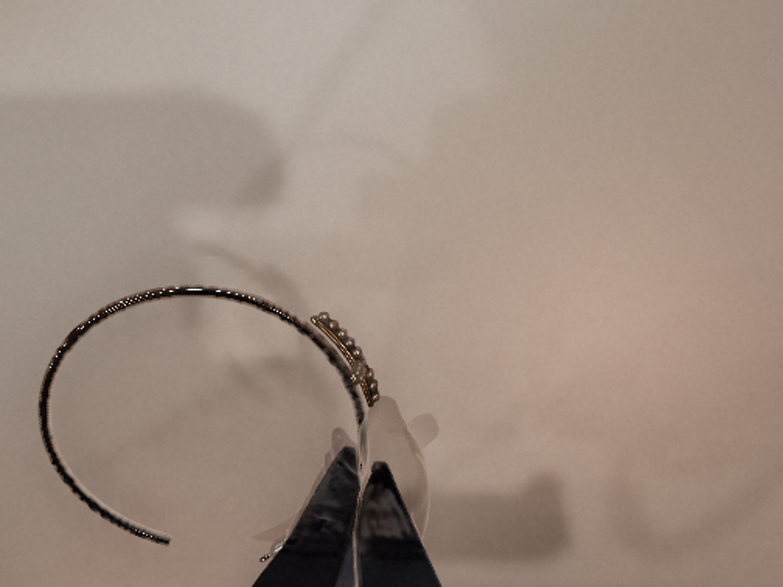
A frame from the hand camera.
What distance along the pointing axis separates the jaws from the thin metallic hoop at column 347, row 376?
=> 0.4 inches
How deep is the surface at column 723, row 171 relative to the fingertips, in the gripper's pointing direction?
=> 2.7 inches
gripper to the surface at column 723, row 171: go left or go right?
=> Right
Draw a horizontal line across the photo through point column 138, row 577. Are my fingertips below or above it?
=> Above
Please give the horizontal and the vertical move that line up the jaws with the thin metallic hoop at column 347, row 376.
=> Left: 0.1 inches; up: 0.5 inches
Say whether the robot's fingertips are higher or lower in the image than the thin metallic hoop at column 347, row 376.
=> Lower
